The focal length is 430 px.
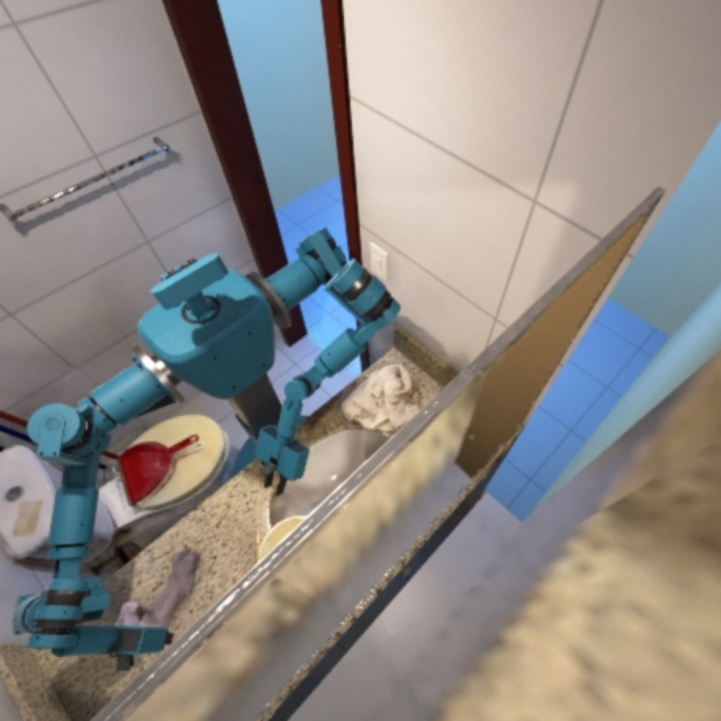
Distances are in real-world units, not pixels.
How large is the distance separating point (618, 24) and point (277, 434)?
1.02m

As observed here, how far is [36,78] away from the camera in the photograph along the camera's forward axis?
1.38m

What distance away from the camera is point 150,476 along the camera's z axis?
6.169 feet

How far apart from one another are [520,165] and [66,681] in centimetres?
159.1

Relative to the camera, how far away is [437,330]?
1.36 metres

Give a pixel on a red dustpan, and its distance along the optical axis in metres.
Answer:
(141,484), 1.864 metres

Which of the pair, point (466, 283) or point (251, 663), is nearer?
point (251, 663)

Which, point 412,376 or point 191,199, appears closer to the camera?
point 412,376

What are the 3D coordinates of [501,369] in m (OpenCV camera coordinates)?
(0.170, 0.014, 0.494)

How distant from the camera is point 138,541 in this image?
207.1cm

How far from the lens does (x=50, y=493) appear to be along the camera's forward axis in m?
1.53

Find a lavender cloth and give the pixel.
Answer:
(177, 588)

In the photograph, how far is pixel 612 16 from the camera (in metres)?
0.57

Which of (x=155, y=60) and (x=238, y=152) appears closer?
(x=155, y=60)

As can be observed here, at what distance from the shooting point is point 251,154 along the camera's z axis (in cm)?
183.1

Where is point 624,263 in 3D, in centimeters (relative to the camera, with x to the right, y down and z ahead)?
(48.0, -17.1, 74.0)

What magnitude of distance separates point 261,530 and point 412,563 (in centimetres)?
102.4

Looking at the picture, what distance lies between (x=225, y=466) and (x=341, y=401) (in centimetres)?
77.5

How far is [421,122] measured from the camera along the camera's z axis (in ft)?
3.04
